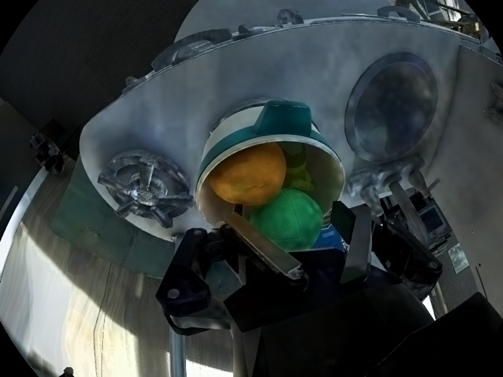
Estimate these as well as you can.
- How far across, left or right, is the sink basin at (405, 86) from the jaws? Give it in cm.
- 19.7 cm to the right
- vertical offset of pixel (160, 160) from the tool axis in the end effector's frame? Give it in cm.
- 3.4 cm up
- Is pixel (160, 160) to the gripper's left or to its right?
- left
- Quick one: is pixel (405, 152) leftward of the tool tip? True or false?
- false
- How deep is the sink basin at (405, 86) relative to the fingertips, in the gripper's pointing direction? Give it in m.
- 0.084 m
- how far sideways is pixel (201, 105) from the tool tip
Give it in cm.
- 8.2 cm to the left
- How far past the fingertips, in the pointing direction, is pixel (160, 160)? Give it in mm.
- 50 mm
